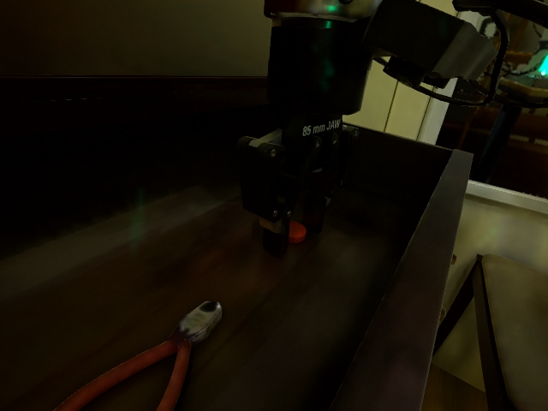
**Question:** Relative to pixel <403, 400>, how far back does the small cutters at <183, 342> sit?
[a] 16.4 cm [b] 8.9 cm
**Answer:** b

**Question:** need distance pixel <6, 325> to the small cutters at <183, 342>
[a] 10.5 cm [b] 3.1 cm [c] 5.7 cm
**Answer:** a

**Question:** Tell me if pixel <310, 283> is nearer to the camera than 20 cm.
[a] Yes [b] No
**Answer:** b

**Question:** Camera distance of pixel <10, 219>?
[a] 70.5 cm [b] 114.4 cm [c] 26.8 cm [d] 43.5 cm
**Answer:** c

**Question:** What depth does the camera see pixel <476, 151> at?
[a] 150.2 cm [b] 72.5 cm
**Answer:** b

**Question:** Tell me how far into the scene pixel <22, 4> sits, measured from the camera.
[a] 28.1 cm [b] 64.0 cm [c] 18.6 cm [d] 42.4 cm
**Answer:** c

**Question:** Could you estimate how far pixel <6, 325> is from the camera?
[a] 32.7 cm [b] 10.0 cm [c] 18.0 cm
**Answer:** c

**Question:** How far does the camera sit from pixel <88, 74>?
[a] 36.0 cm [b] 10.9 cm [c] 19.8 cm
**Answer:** c

